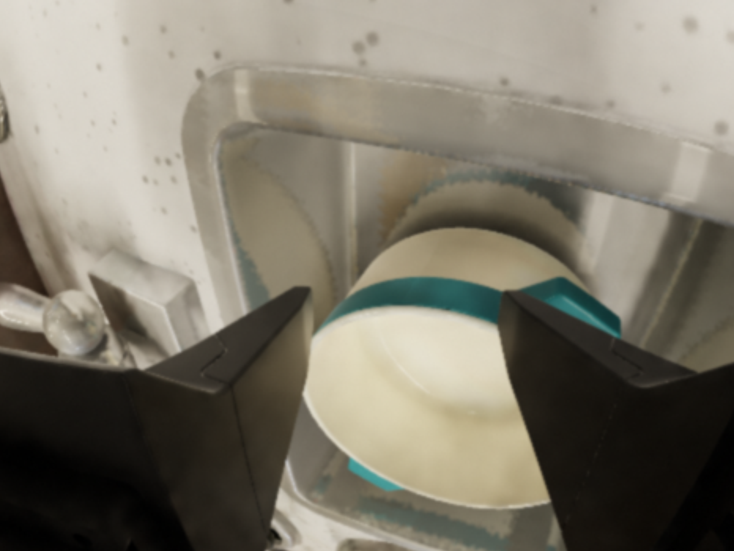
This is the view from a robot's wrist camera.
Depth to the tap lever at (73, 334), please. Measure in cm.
The camera is separated from the tap lever at (73, 334) by 14.0 centimeters.

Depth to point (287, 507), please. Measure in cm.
The camera is separated from point (287, 507) by 28.6 centimeters.

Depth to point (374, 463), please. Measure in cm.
The camera is separated from point (374, 463) by 21.4 centimeters.

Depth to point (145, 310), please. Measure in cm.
The camera is separated from point (145, 310) by 16.7 centimeters.

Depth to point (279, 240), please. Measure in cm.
The camera is separated from point (279, 240) by 16.6 centimeters.

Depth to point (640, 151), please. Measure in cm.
The camera is separated from point (640, 151) by 7.9 centimeters.

